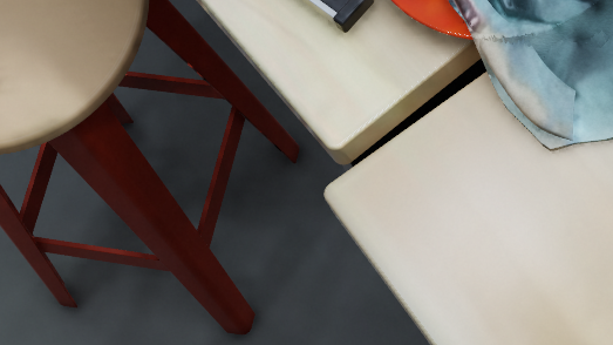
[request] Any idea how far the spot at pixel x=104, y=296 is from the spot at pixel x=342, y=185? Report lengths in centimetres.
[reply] 122
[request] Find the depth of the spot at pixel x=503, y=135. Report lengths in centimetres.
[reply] 175
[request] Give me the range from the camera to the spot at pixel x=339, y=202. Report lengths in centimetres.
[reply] 176
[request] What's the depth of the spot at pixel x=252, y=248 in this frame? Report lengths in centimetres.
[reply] 291
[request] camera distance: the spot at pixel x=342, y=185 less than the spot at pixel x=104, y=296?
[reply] Yep
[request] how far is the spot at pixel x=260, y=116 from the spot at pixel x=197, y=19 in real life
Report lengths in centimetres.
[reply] 34
